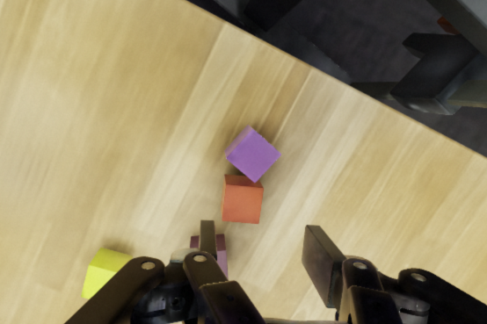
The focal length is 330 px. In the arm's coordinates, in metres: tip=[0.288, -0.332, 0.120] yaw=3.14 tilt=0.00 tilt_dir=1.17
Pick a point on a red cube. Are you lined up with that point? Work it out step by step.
Red cube: pixel (244, 209)
Going straight down, the gripper lands at: (247, 206)
Error right in the picture ≈ -0.002 m
Error up in the picture ≈ -0.002 m
Picture right, in the arm's axes = (cos(yaw), sin(yaw)) = (cos(3.14), sin(3.14)) = (-1.000, 0.002)
Picture up, in the arm's axes = (-sin(yaw), cos(yaw)) = (-0.002, -1.000)
Move = error right · picture right + error up · picture up = -0.002 · (-1.000, 0.002) + (-0.002) · (-0.002, -1.000) = (0.002, 0.002) m
Goal = tip + move = (0.288, -0.332) + (0.002, 0.002) = (0.290, -0.330) m
Length of the move = √(0.002² + 0.002²) = 0.003 m
Lined up (within 0.02 m)? 0.003 < 0.02, so yes
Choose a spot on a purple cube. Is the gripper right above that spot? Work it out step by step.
Purple cube: pixel (260, 157)
Going straight down, the gripper lands at: (247, 206)
Error right in the picture ≈ 0.006 m
Error up in the picture ≈ 0.033 m
Picture right, in the arm's axes = (cos(yaw), sin(yaw)) = (cos(3.14), sin(3.14)) = (-1.000, 0.002)
Picture up, in the arm's axes = (-sin(yaw), cos(yaw)) = (-0.002, -1.000)
Move = error right · picture right + error up · picture up = 0.006 · (-1.000, 0.002) + 0.033 · (-0.002, -1.000) = (-0.006, -0.033) m
Goal = tip + move = (0.288, -0.332) + (-0.006, -0.033) = (0.282, -0.365) m
Length of the move = √((-0.006)² + (-0.033)²) = 0.034 m
Lined up (within 0.02 m)? 0.034 ≥ 0.02, so no
